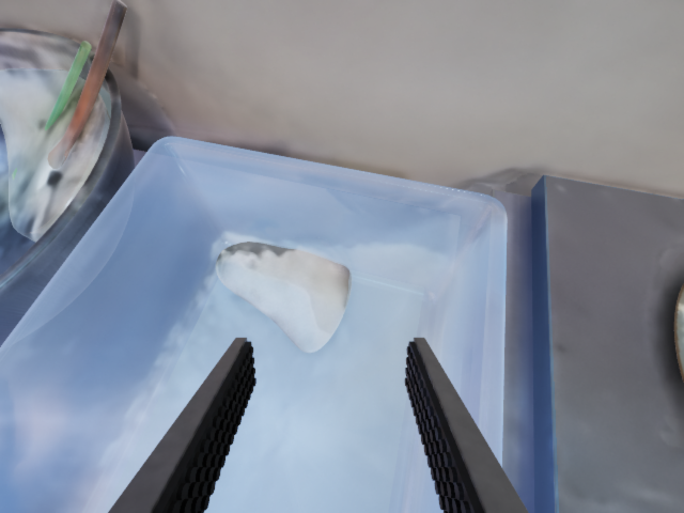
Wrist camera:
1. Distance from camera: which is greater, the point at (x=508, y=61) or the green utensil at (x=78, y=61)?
green utensil at (x=78, y=61)
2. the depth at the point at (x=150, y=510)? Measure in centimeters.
6.2
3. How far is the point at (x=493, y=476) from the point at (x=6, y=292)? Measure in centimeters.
30.3
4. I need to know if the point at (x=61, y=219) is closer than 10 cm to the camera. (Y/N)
N.
